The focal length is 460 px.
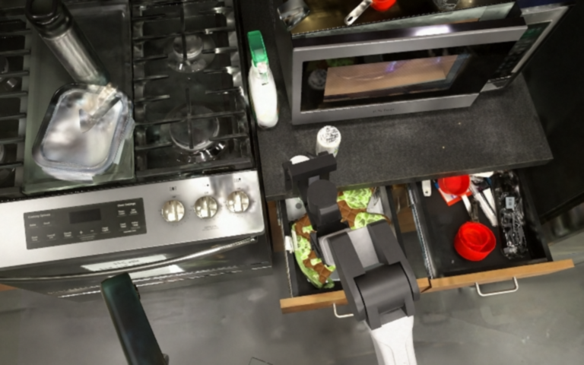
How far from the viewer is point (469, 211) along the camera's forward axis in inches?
45.84

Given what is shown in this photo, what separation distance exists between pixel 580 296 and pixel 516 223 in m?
0.952

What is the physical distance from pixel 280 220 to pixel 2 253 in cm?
61.5

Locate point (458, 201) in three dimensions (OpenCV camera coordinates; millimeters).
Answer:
(439, 51, 1200)

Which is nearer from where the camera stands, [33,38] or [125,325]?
[125,325]

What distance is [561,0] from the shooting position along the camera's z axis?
87.6 cm

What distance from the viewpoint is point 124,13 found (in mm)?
1116

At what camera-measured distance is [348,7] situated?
34.30 inches

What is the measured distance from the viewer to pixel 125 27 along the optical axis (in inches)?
43.37

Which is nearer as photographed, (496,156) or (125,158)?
(125,158)

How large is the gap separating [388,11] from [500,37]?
0.218 metres

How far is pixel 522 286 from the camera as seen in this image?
1.830m

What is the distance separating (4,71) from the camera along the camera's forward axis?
1.115 meters

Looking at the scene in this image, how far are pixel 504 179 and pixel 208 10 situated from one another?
0.862 m

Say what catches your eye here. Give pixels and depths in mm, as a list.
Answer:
- stove knob (202,209): 949 mm
- red measuring cup (457,242): 1121 mm
- stove grate (138,9): 1137 mm

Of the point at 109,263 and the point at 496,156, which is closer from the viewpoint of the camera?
the point at 496,156

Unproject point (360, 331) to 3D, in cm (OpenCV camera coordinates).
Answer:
(26.6, 57.8, 176.7)

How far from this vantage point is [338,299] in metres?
1.034
